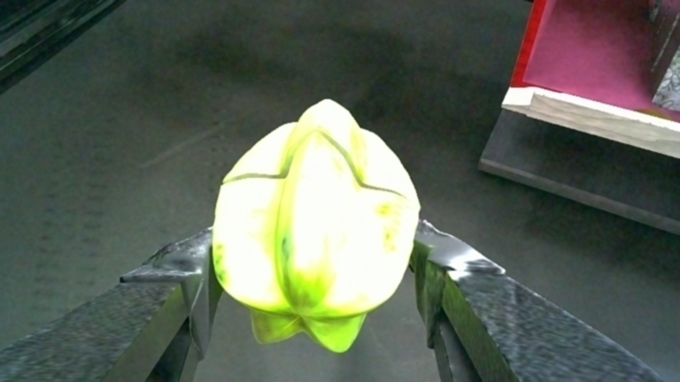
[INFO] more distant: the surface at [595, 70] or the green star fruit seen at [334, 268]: the surface at [595, 70]
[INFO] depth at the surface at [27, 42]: 34 cm
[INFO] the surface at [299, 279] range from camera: 11 cm
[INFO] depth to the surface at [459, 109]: 32 cm
